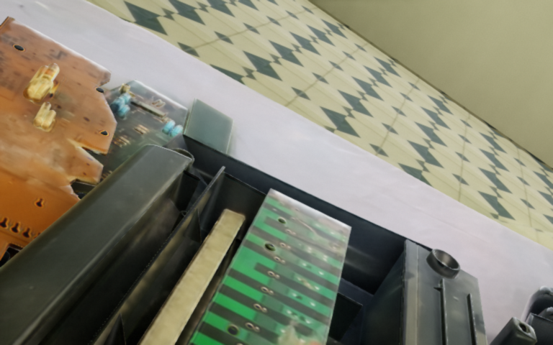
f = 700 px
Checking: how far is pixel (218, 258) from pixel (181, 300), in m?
0.041 m
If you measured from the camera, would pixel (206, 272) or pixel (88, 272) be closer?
pixel (88, 272)
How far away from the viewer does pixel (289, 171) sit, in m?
0.514 m
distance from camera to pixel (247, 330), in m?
0.255 m
